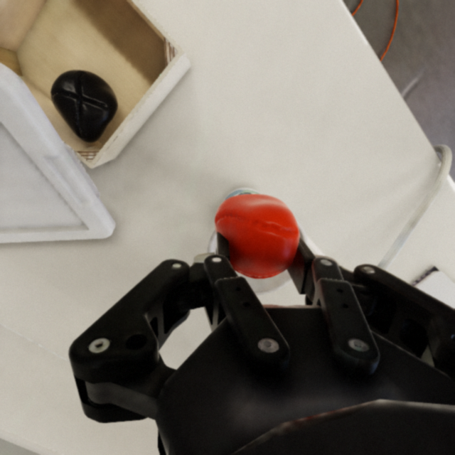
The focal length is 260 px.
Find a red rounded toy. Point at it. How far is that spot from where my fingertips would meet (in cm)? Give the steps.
Where the fingertips would meet: at (254, 244), depth ≈ 17.2 cm
Red rounded toy: at (271, 246), depth ≈ 13.2 cm
Ahead = object depth - fingertip depth = 13.2 - 17.2 = -4.0 cm
Right of the fingertips ≈ 0.4 cm
Down from the fingertips ≈ -0.2 cm
Distance = √(ahead² + right² + down²) = √((-4.0)² + 0.4² + (-0.2)²) = 4.0 cm
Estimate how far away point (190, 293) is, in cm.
11.9
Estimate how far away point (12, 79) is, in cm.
17.0
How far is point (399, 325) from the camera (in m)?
0.107
